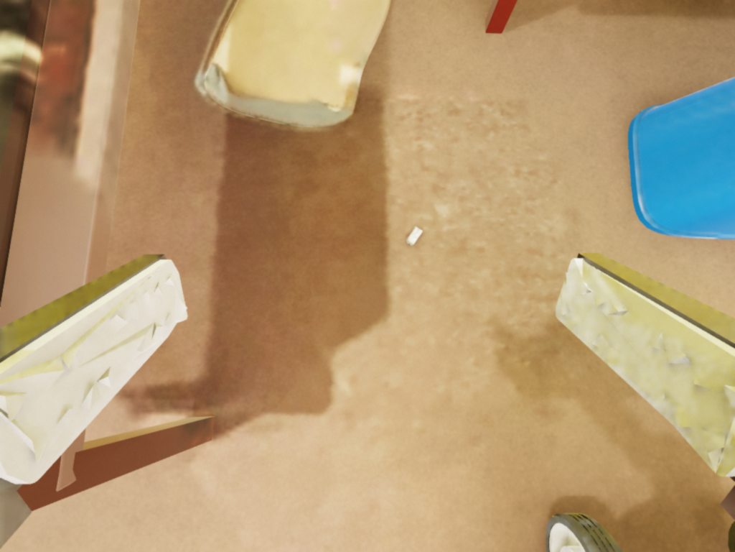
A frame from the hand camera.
Is it the spot at 33,158 or the spot at 578,536 that's closer to the camera? the spot at 33,158
How far are the spot at 493,173 and the spot at 265,195 from each other? 46.3 cm
Distance of the spot at 493,173 from camera < 30 cm? nope
How far off is the spot at 698,270 from whoever took this picture? 61.6 cm
Determine whether the spot at 572,74 is positioned at a distance of less than 43 cm from the camera. nope
